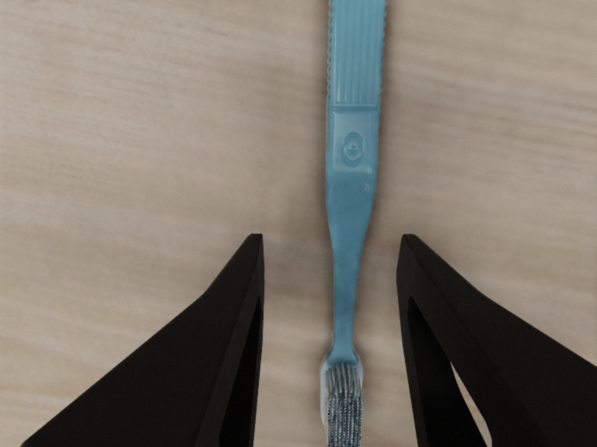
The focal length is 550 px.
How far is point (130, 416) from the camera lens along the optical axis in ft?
0.210

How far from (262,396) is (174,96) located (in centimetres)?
9.6

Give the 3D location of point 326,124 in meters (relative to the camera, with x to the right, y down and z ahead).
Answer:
(0.007, -0.024, 0.134)

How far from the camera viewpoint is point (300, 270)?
15.2cm

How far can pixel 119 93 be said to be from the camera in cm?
13.0

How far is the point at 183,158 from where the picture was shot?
0.137m

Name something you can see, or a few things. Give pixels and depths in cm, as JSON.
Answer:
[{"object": "blue toothbrush", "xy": [357, 58], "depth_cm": 12.0}]

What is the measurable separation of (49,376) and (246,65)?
0.113 metres

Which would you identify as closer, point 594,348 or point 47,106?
point 47,106

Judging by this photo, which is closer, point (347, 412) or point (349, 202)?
point (349, 202)

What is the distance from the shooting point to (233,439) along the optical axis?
0.108 meters

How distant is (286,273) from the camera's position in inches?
6.00

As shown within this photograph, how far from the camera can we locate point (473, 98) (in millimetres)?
131

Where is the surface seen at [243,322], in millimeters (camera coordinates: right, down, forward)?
(-9, 17, 95)

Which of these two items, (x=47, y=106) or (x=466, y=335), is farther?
(x=47, y=106)

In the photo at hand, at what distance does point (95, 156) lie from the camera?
13.7 centimetres

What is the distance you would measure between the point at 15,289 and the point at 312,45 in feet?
0.347

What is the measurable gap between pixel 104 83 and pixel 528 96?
0.329 ft
